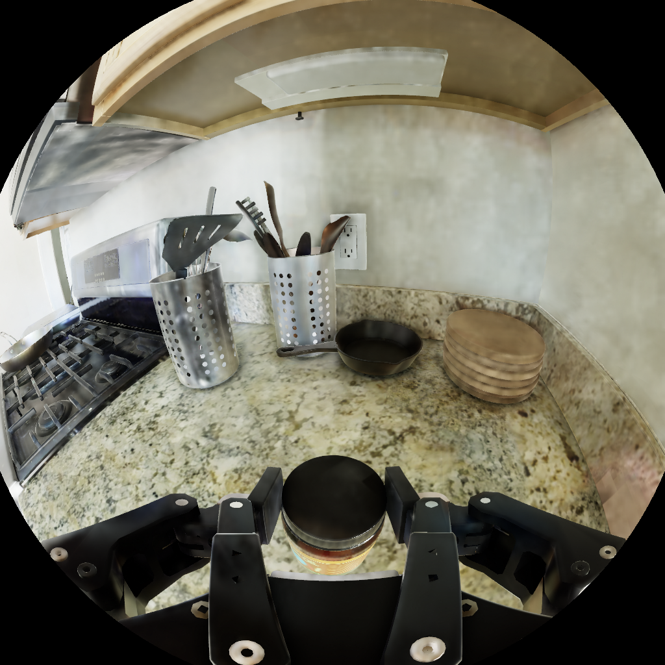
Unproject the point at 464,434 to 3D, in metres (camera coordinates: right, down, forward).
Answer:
(0.167, 0.129, 0.266)

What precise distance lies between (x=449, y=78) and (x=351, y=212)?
0.32 meters

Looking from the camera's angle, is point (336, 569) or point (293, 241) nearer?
point (336, 569)

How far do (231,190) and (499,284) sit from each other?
61.4 cm

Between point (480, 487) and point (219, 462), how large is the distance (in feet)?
0.96

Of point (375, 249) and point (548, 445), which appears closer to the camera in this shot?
point (548, 445)

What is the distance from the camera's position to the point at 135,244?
42.1 centimetres

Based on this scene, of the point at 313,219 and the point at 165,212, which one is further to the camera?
the point at 165,212

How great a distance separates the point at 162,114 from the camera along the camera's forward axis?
0.838ft

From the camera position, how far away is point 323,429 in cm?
29.2

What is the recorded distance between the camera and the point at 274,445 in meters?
0.27

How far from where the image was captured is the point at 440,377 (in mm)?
375

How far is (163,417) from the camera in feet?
0.96

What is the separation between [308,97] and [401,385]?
521 mm

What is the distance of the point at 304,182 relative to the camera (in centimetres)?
43.2

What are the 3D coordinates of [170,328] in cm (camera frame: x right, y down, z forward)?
(-23.4, -0.5, 30.6)

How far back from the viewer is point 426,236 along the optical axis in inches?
16.60
